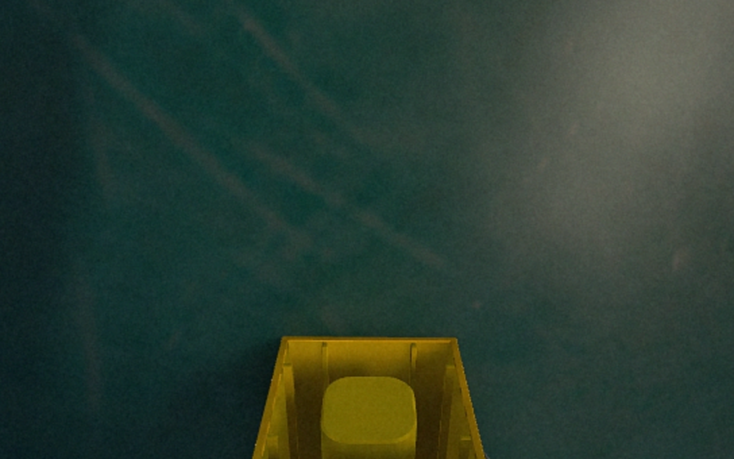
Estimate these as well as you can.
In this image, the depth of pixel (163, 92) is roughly 80 millimetres.
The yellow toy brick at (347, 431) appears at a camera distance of 79 millimetres.
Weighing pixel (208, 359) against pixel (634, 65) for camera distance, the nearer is pixel (634, 65).
